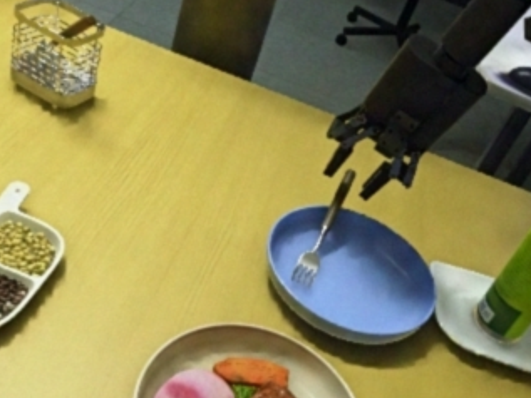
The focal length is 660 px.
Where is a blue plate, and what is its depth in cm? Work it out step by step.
Pixel: (382, 288)
Opposite edges: (269, 235), (430, 316)
Size in the image = √((430 − 269)² + (316 − 235)²) = 180 px
True size ≈ 20.6 cm
Depth = focal length × true size ÷ size in the image = 660 × 20.6 ÷ 180 = 75.5 cm
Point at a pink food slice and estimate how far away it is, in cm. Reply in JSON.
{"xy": [176, 397], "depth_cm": 57.5}
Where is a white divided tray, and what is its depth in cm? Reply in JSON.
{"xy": [10, 211], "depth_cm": 68.0}
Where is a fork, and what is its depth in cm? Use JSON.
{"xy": [342, 191], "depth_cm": 83.6}
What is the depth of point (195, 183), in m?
0.845
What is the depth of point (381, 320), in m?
0.754
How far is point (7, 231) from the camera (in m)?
0.669
